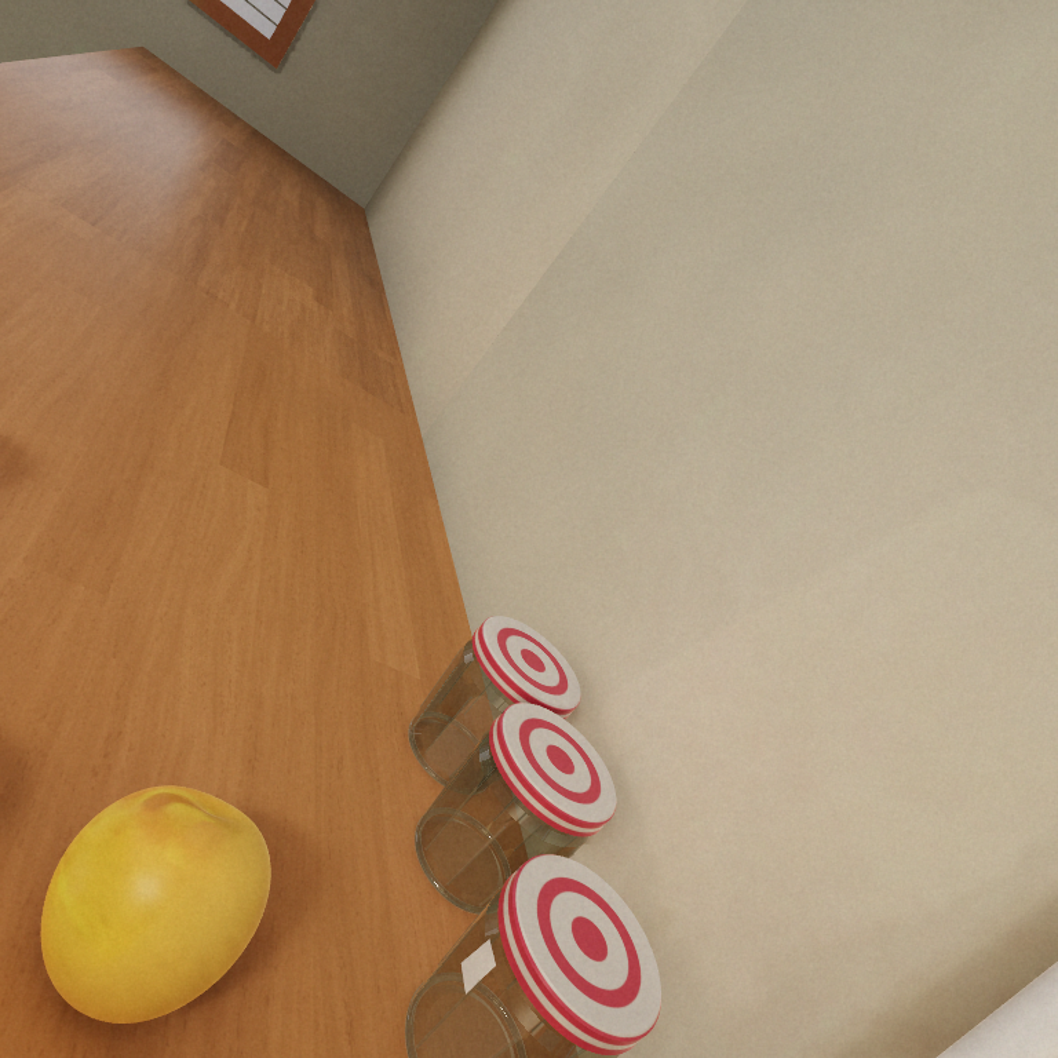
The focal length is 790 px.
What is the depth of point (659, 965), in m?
0.43
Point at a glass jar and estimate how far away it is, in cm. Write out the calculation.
Position in the image: (500, 790)
Opposite edges: (434, 888), (585, 737)
Span in the image = √((585 - 434)² + (888 - 737)²) = 214 px
Physical span ≈ 12.9 cm
Depth = focal length · physical span / span in the image = 790 · 12.9 / 214 = 47.6 cm
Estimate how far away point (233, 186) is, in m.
1.56
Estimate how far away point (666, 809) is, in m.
0.47
